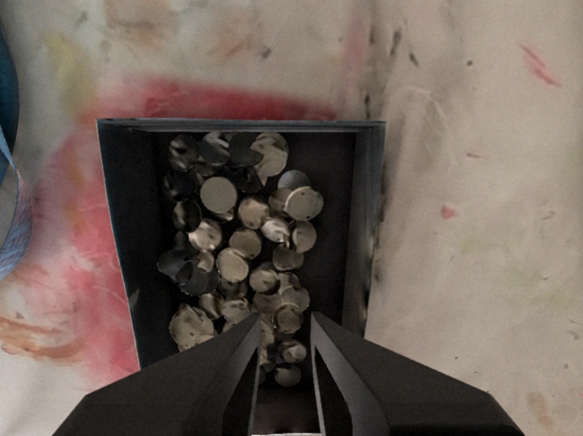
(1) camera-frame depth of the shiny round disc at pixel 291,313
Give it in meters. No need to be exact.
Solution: 0.12 m
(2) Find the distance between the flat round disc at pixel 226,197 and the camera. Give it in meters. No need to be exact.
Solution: 0.10 m
